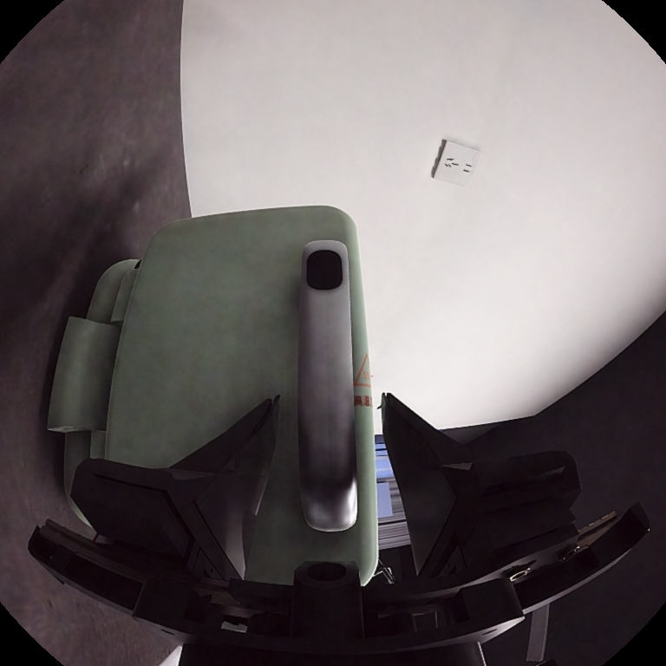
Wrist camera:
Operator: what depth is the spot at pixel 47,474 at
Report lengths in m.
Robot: Approximately 0.136 meters.
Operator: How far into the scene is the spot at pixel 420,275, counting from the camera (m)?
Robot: The depth is 0.706 meters.
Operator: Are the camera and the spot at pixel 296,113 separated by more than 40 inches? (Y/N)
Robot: N
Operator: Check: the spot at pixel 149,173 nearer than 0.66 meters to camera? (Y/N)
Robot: Y
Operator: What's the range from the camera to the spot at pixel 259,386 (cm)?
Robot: Its depth is about 14.8 centimeters.
